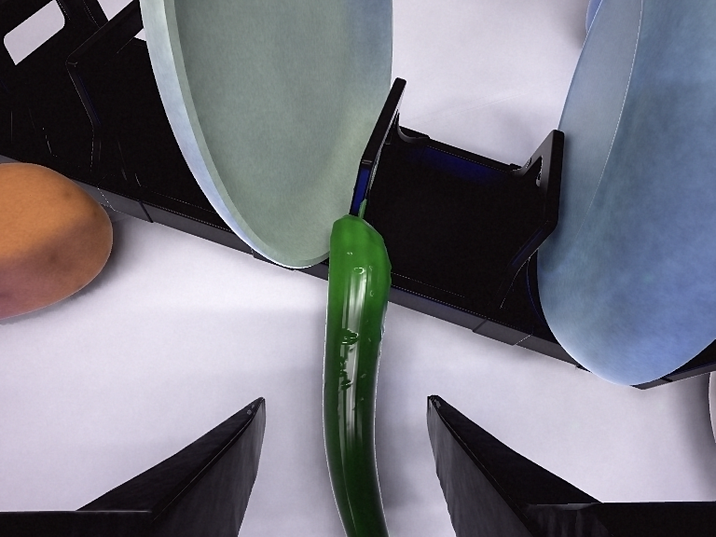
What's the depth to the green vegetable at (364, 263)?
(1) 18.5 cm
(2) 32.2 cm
1
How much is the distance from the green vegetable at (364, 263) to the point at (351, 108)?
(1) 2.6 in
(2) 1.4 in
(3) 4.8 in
3
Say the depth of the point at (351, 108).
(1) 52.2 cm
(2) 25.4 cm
2
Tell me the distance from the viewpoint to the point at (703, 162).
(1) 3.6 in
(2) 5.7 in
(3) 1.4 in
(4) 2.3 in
1
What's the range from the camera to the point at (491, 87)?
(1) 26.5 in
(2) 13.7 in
2
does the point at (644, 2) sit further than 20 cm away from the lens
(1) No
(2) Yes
1
